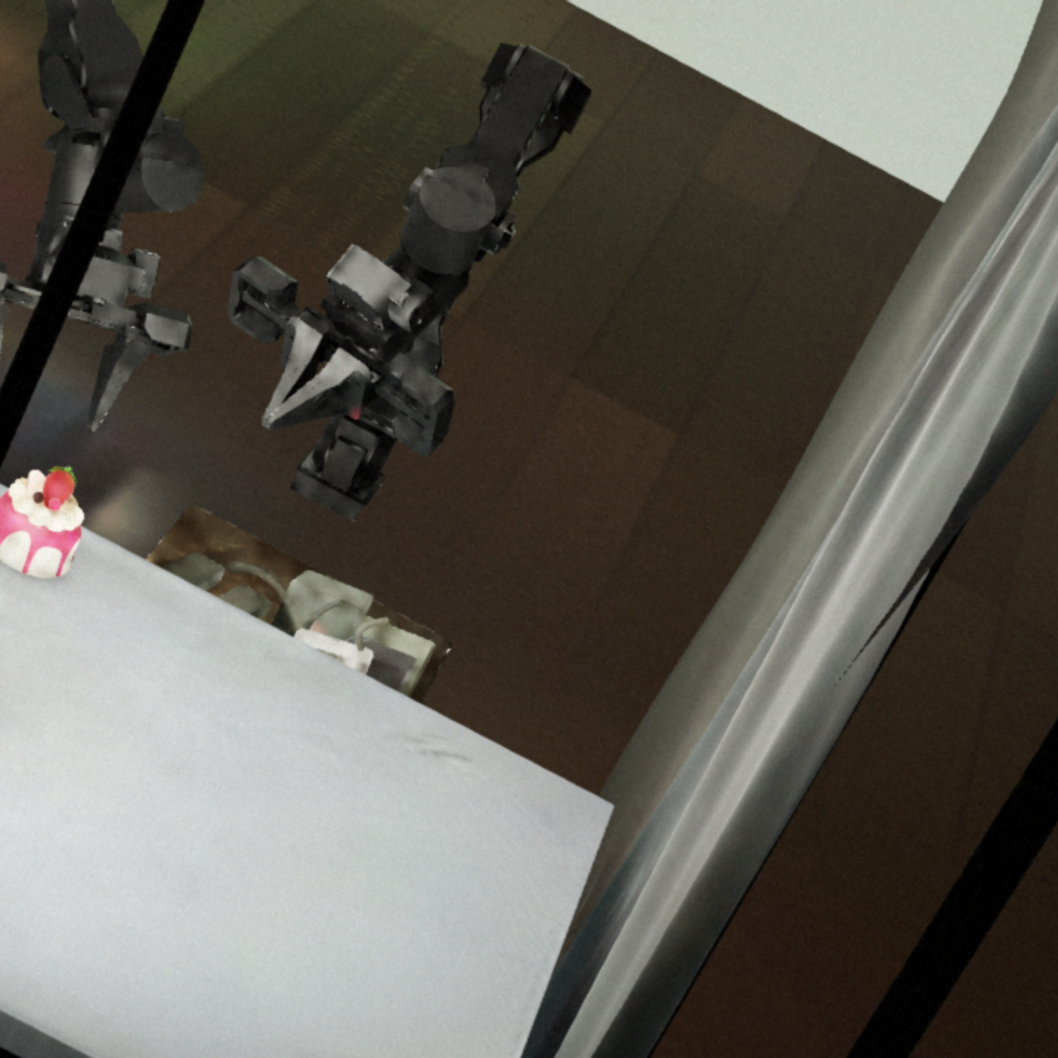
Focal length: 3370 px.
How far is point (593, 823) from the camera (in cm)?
254.1
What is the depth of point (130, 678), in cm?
241.3
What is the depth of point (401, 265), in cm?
245.3
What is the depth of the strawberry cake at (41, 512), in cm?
249.7
